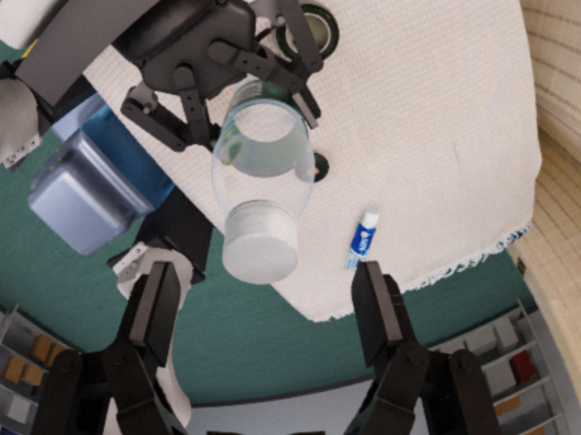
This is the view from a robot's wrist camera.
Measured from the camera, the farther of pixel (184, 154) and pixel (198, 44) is pixel (184, 154).
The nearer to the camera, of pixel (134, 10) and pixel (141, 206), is pixel (134, 10).
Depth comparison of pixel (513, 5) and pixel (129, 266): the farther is pixel (129, 266).
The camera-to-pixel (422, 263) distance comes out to seventy-five centimetres.
